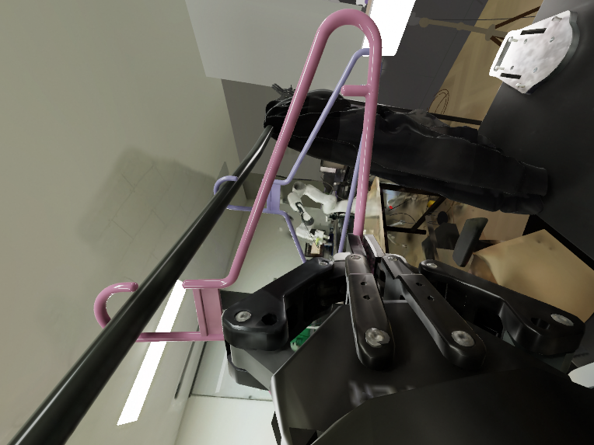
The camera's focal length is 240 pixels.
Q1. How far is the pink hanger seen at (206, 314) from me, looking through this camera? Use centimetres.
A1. 19.3 cm.

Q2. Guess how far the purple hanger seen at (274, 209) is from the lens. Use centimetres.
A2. Estimated at 36.0 cm.

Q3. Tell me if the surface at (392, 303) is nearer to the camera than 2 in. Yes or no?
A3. No

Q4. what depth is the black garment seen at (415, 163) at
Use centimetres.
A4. Somewhere near 59.4 cm.

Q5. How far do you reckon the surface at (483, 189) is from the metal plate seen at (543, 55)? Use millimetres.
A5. Approximately 390 mm.

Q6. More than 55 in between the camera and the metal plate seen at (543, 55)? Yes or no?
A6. No

